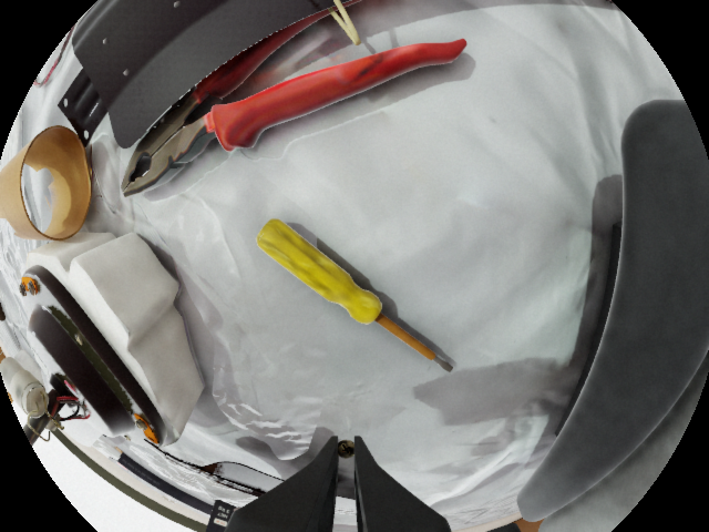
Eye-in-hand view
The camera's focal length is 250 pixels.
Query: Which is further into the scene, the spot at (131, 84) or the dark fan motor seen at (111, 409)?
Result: The dark fan motor seen at (111, 409)
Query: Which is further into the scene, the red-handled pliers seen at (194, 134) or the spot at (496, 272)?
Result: The spot at (496, 272)
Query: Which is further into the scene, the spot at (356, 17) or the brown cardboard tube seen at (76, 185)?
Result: The brown cardboard tube seen at (76, 185)
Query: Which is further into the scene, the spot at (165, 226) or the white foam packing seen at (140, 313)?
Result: The spot at (165, 226)
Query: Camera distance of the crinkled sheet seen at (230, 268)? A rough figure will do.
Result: Approx. 0.12m
